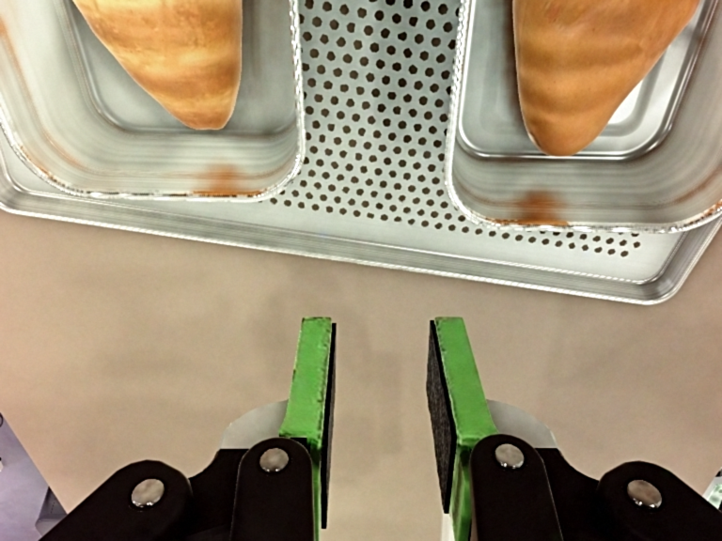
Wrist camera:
(1) How far into the scene is the spot at pixel 211,320, counting from the camera?
Solution: 13.8 inches
(2) How far into the scene is the spot at pixel 30,369, counting from the camera?
Solution: 15.3 inches
(3) How far into the scene is the silver perforated tray located at 312,233, counting from the camera?
Solution: 11.9 inches
(4) How far into the scene is the spot at pixel 144,48, counting from the camera?
Solution: 8.0 inches
(5) How far into the scene is the spot at pixel 575,262, counting from the camera?
Solution: 12.1 inches
